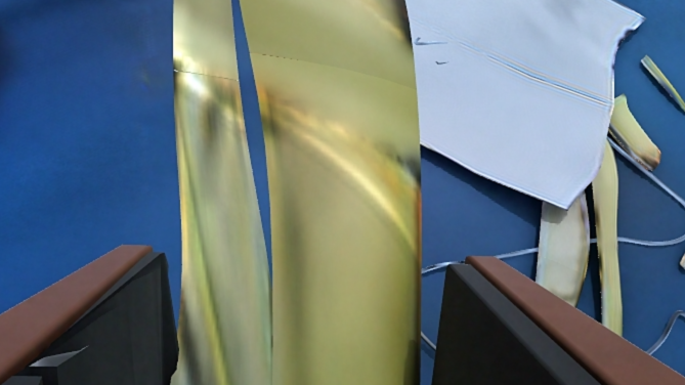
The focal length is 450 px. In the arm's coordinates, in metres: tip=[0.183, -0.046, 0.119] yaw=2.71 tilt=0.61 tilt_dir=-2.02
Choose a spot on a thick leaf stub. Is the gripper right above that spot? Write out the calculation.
Thick leaf stub: pixel (619, 116)
Spot straight below the gripper: (297, 376)
Gap right in the picture ≈ 0.179 m
Gap up in the picture ≈ 0.147 m
Picture right, in the arm's axes = (cos(yaw), sin(yaw)) = (cos(2.71), sin(2.71)) = (-0.908, 0.418)
Picture up, in the arm's axes = (-sin(yaw), cos(yaw)) = (-0.418, -0.908)
Move = gap right * picture right + gap up * picture up = 0.179 * (-0.908, 0.418) + 0.147 * (-0.418, -0.908) = (-0.224, -0.059) m
New position = tip + move = (0.183, -0.046) + (-0.224, -0.059) = (-0.041, -0.105) m
Distance to move = sqrt((-0.224)^2 + (-0.059)^2) = 0.232 m
Lined up (within 0.02 m)? 0.232 >= 0.02, so no
